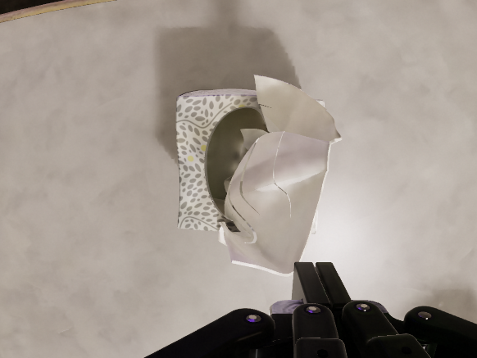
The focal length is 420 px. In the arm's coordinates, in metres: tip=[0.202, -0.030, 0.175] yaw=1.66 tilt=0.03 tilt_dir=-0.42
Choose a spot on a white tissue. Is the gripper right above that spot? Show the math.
White tissue: at (299, 153)
Where the gripper would land: (292, 218)
Error right in the image ≈ 0.002 m
Error up in the image ≈ 0.040 m
Image right, in the arm's axes = (cos(yaw), sin(yaw)) = (cos(1.66), sin(1.66)) = (-0.089, 0.996)
Image up, in the arm's axes = (-sin(yaw), cos(yaw)) = (-0.996, -0.089)
Move = error right · image right + error up · image up = 0.002 · (-0.089, 0.996) + 0.040 · (-0.996, -0.089) = (-0.040, -0.002) m
New position = tip + move = (0.202, -0.030) + (-0.040, -0.002) = (0.162, -0.032) m
Length of the move = √((-0.040)² + (-0.002)²) = 0.040 m
Lined up (within 0.02 m)? 0.040 ≥ 0.02, so no
